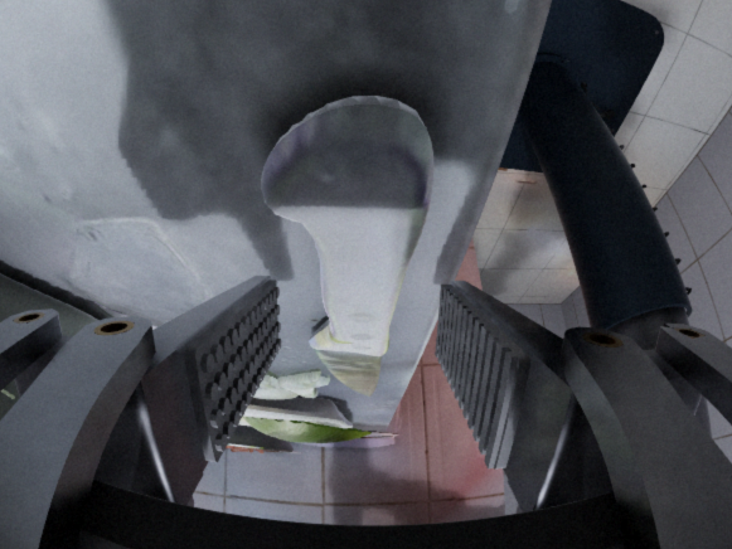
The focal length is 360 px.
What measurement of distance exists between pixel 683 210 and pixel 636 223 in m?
1.230

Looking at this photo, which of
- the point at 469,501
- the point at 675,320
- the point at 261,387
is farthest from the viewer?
the point at 469,501

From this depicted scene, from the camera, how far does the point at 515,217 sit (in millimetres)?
1448

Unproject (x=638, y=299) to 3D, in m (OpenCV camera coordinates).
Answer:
(0.326, 0.027, 0.344)

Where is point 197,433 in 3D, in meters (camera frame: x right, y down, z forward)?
(-0.028, 0.026, 0.050)

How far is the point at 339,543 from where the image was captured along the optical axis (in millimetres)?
18

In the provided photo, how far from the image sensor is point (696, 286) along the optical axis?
3.350 feet

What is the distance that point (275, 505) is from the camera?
0.726m

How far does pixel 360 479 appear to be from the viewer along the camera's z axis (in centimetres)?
75.8

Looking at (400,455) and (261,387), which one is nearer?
(261,387)

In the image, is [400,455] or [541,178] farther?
[541,178]

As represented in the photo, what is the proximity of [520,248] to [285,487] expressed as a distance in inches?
57.82

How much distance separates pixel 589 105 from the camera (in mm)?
515

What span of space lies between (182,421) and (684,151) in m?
1.683

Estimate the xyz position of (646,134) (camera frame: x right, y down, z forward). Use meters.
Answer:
(1.018, -0.520, 0.959)

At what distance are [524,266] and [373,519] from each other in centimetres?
150.7

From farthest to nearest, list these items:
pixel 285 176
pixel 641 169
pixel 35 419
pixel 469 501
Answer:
1. pixel 641 169
2. pixel 469 501
3. pixel 285 176
4. pixel 35 419

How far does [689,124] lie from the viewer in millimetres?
864

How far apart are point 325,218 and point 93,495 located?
0.057m

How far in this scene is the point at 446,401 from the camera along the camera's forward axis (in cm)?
84.3

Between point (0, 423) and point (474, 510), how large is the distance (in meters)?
0.927

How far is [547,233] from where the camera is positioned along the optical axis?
1536 mm

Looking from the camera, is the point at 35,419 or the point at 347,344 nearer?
the point at 35,419
